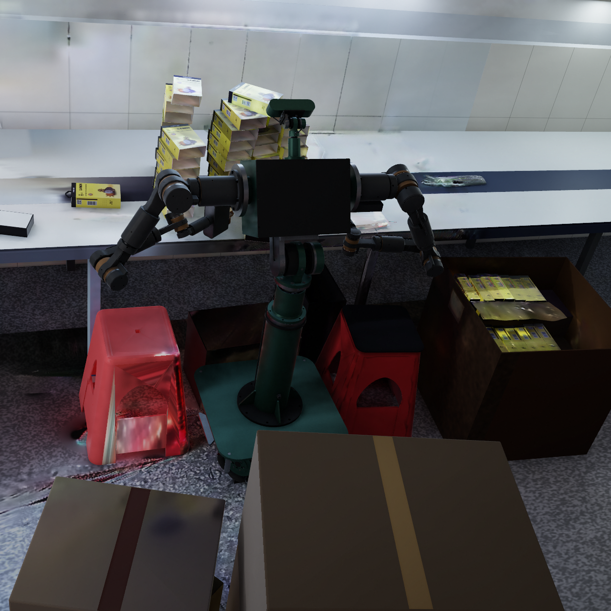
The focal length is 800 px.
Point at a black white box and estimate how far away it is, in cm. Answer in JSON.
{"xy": [15, 222], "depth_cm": 281.7}
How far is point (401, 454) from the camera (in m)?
1.86
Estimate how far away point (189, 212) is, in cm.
313.5
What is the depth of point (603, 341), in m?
3.33
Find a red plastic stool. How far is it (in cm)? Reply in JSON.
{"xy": [144, 356], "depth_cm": 282.3}
